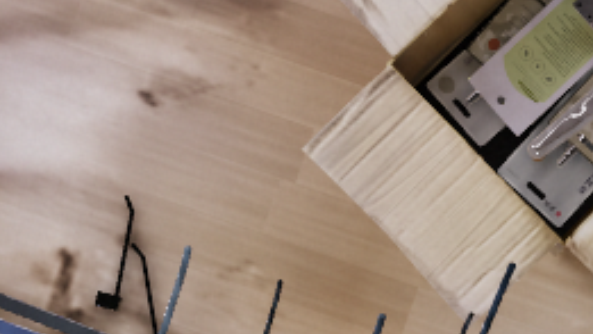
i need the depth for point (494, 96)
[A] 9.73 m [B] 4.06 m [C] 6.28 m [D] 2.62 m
[D] 2.62 m
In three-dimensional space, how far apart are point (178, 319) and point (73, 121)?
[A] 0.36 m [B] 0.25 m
[B] 0.25 m
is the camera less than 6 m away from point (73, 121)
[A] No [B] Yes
[B] Yes
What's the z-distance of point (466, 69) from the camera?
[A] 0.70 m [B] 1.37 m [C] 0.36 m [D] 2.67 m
[D] 2.67 m
